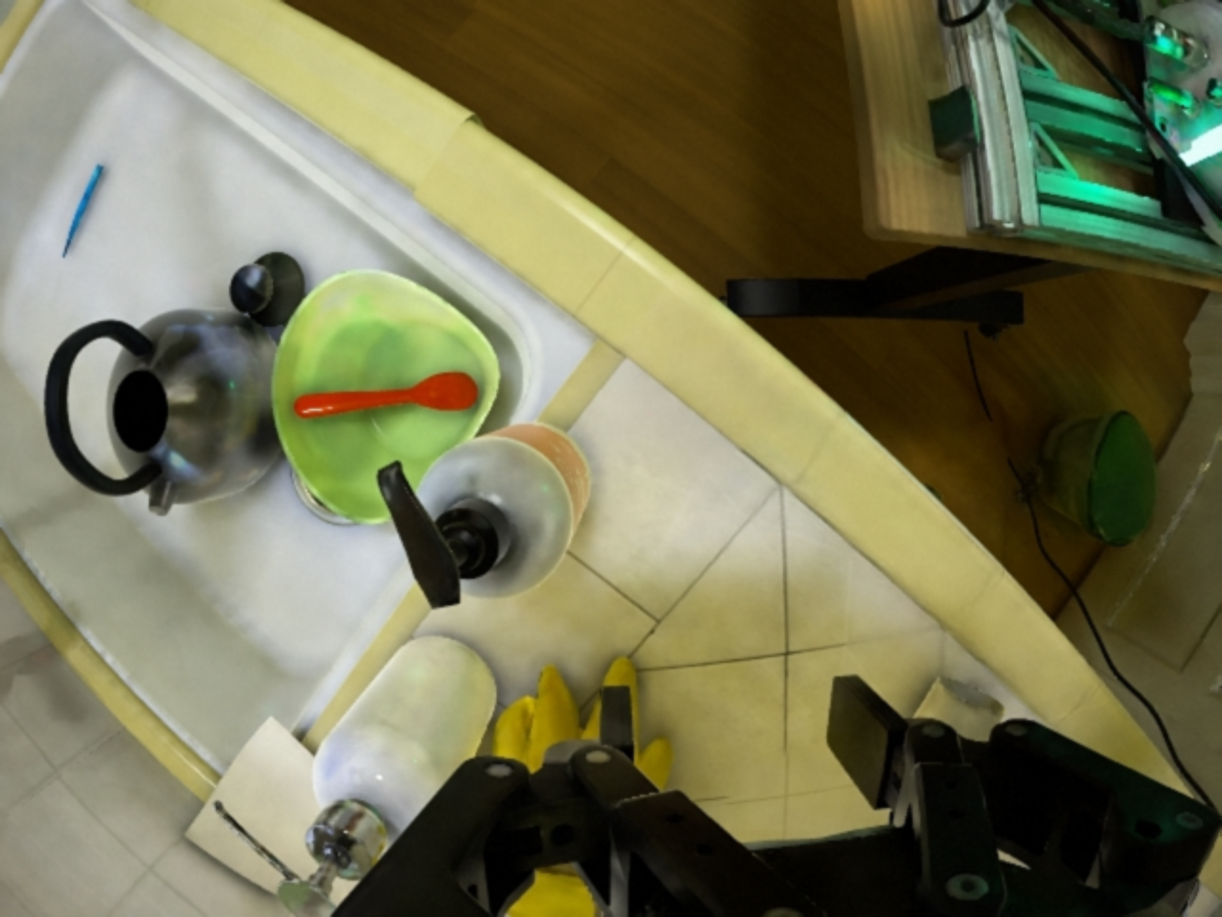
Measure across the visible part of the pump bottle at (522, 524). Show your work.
Real span ~ 6.1 cm
Edge pixels: (483, 435), (547, 578)
Span in the image = sqrt((547 - 483)**2 + (578 - 435)**2) = 157 px
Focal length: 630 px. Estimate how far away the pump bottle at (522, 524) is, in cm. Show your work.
Distance = focal length * real span / span in the image = 630 * 6.1 / 157 = 24.5 cm
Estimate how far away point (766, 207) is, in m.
1.20
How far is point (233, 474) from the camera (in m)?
0.48
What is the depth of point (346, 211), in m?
0.50
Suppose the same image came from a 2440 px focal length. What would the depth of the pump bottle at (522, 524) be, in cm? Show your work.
Distance = focal length * real span / span in the image = 2440 * 6.1 / 157 = 94.8 cm
